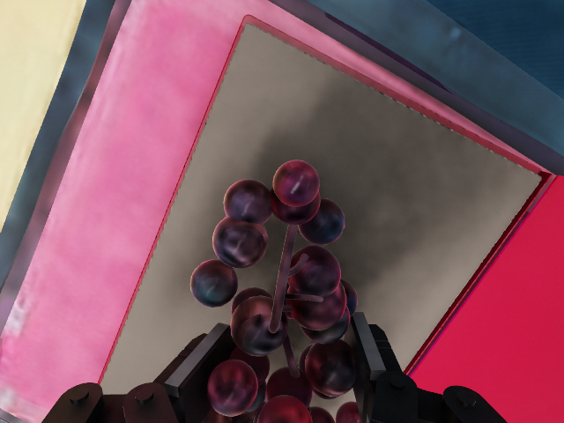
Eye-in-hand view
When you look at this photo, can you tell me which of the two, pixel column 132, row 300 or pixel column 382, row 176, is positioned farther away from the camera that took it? pixel column 132, row 300
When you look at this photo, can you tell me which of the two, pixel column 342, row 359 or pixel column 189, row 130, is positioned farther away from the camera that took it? pixel column 189, row 130
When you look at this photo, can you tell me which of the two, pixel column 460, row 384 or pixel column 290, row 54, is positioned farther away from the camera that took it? pixel column 460, row 384
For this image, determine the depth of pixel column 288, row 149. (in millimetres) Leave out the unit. 164
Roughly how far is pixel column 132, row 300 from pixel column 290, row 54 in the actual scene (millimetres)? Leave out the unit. 148
